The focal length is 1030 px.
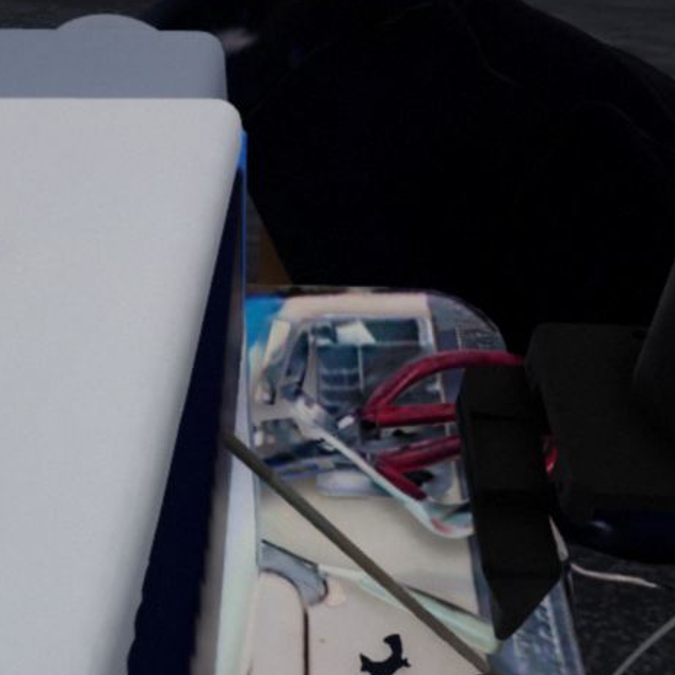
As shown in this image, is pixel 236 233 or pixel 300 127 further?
pixel 300 127

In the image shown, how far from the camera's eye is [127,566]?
0.660 ft

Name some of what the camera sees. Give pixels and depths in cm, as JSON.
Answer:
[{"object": "red handled shears", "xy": [392, 466], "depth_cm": 52.6}, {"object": "long thin rod", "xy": [296, 504], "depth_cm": 29.9}, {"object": "small black scrap", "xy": [374, 669], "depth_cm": 45.3}]

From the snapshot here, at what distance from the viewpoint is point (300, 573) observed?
493mm

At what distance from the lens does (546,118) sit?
3.645ft

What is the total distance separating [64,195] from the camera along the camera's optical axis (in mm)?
291

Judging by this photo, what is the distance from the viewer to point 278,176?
126.1cm

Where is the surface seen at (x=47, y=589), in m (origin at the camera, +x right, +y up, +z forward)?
(-0.054, -0.047, 0.190)

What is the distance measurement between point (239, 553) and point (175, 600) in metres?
0.200

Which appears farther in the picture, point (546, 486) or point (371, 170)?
point (371, 170)

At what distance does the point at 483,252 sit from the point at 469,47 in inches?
10.21

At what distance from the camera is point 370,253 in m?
1.141

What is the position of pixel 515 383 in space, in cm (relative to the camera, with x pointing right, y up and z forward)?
(5.2, -1.3, 30.0)

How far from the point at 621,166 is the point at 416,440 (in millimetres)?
607

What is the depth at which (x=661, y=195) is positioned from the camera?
105.3 centimetres

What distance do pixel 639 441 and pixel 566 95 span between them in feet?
3.028

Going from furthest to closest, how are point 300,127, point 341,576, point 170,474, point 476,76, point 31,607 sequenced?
1. point 300,127
2. point 476,76
3. point 341,576
4. point 170,474
5. point 31,607

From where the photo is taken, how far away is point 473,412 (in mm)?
295
